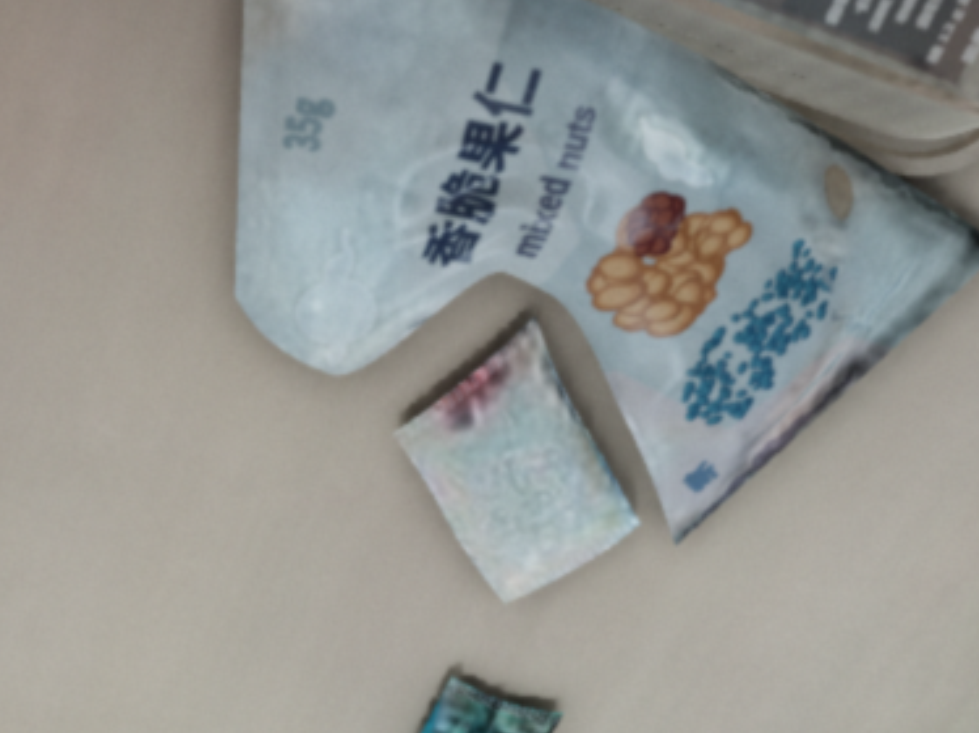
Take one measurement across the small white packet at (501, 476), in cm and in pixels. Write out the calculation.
Real size ~ 4.5 cm
Edges: (444, 512), (583, 425)
Apparent size = sqrt((583 - 444)**2 + (512 - 425)**2) = 164 px
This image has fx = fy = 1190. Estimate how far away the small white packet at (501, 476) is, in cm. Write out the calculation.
Depth = focal length * real size / apparent size = 1190 * 4.5 / 164 = 32.7 cm
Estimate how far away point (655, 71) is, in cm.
26.5
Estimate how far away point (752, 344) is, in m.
0.298
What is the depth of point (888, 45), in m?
0.238
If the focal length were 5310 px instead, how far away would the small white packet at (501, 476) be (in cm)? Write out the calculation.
Depth = focal length * real size / apparent size = 5310 * 4.5 / 164 = 145.7 cm
